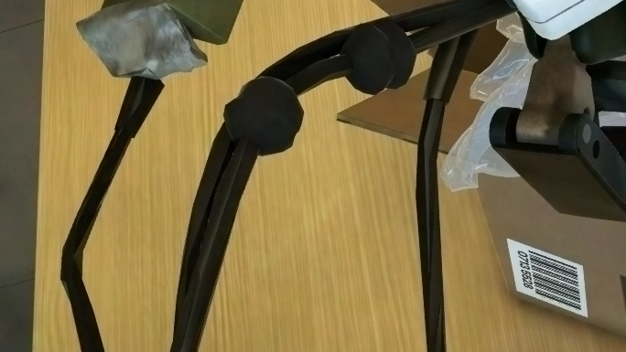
| point (x=463, y=271) depth | 35.4 inches |
| estimated 3D distance, point (x=463, y=271) to point (x=599, y=323) | 4.1 inches |
| Distance (point (x=433, y=213), point (x=447, y=210)) | 25.1 inches |
| point (x=584, y=136) camera depth | 13.4 inches |
| which nearer point (x=433, y=213) or point (x=447, y=210) | Point (x=433, y=213) |
| camera depth of point (x=280, y=161) | 39.1 inches |
| point (x=280, y=161)–point (x=584, y=136) distance | 26.0 inches |
